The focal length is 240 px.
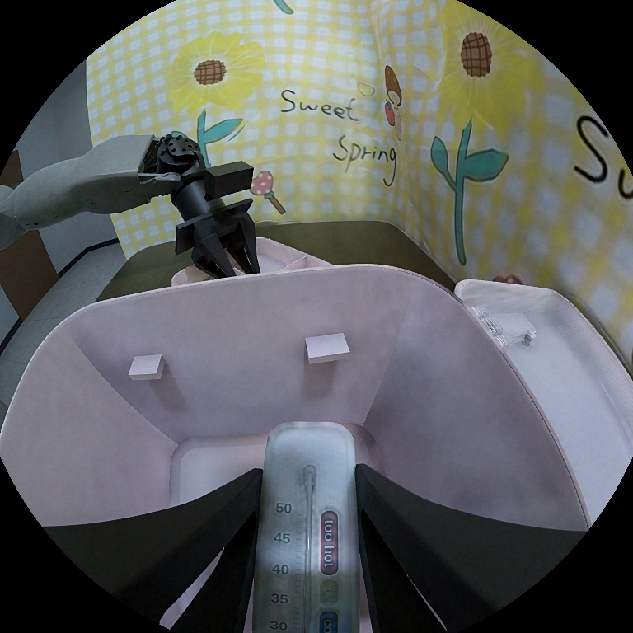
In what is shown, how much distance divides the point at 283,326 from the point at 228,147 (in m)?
0.429

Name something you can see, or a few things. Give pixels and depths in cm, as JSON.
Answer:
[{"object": "white thermometer", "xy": [295, 531], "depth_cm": 4.8}]

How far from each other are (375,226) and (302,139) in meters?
0.233

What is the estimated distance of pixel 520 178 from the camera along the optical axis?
0.127 m

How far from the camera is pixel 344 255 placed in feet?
1.191

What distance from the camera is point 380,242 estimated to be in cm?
40.3

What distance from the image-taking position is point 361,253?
0.369 metres

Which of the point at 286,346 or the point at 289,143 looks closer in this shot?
the point at 286,346

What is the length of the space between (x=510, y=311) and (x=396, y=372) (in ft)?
0.285

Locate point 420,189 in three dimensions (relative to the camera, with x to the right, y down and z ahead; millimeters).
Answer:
(158, -193, 303)

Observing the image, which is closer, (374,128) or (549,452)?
(549,452)

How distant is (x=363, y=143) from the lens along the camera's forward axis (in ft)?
1.351

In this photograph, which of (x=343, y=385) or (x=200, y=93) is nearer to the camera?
(x=343, y=385)

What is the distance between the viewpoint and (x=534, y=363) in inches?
3.60

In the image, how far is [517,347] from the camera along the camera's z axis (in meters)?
0.100

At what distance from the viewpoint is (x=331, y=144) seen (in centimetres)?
38.9

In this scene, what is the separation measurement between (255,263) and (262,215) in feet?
0.727

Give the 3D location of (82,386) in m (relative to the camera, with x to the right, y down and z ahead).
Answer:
(-0.108, 0.033, 0.069)
